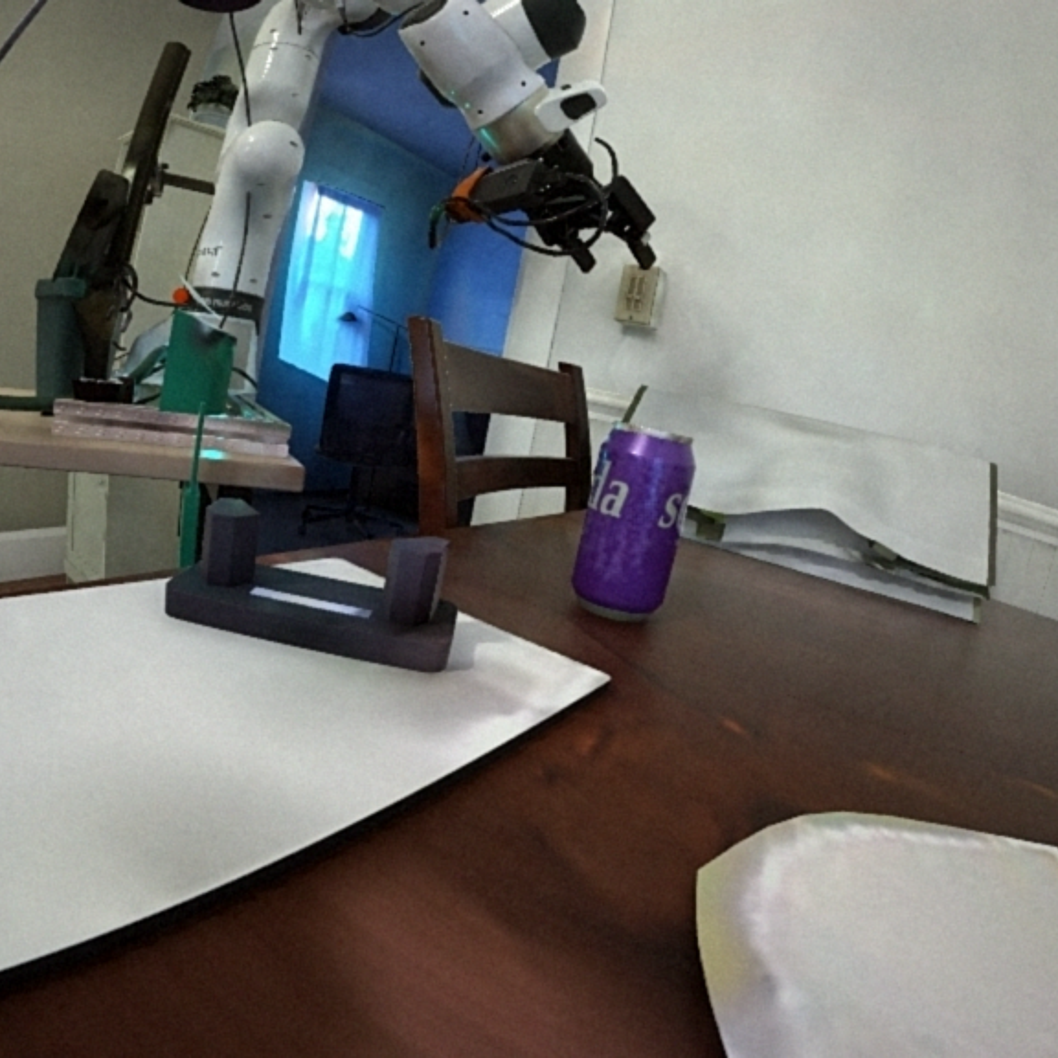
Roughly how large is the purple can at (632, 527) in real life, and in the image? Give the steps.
Actual size ≈ 12.4 cm
Endpoints: (612, 618), (654, 429)
Size in the image = sqrt((654 - 612)^2 + (618 - 429)^2) = 194 px
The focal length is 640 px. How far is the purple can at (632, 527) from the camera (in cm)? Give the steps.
Distance = focal length * actual size / size in the image = 640 * 12.4 / 194 = 40.9 cm
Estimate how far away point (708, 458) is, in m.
0.818
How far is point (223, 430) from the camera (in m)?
0.649
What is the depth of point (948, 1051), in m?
0.091
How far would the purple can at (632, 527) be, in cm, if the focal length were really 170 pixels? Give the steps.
Distance = focal length * actual size / size in the image = 170 * 12.4 / 194 = 10.9 cm
